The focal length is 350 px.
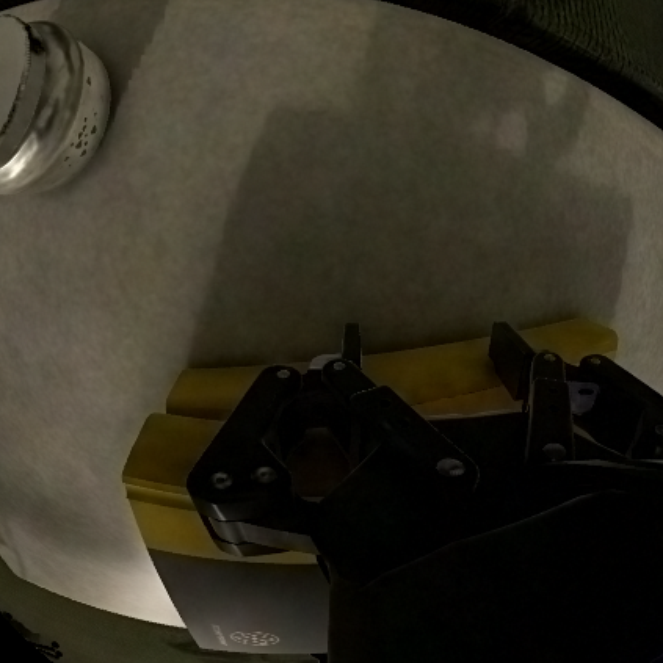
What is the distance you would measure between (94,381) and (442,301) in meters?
0.199

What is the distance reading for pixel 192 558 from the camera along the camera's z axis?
0.107 meters

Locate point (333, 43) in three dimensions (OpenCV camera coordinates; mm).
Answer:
(-3, -134, 125)

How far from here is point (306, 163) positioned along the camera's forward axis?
0.145 m

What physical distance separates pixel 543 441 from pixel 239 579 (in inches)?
4.75

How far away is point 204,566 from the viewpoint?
110mm

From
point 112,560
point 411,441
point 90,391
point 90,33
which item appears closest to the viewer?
point 411,441

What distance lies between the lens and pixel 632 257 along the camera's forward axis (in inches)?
7.53

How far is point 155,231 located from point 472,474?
0.516ft

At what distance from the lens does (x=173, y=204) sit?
144mm

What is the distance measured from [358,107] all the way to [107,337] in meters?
0.172

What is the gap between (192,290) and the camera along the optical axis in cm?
15.9

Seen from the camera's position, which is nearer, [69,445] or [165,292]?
[165,292]

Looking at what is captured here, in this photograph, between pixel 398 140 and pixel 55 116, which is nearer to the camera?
pixel 55 116

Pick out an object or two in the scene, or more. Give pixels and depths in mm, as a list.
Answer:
- silver cylinder [18,80]: 63 mm

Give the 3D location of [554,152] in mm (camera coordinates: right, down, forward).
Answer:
(131, -101, 156)

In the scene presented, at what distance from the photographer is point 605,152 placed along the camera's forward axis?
6.29 inches

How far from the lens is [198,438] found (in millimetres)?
118
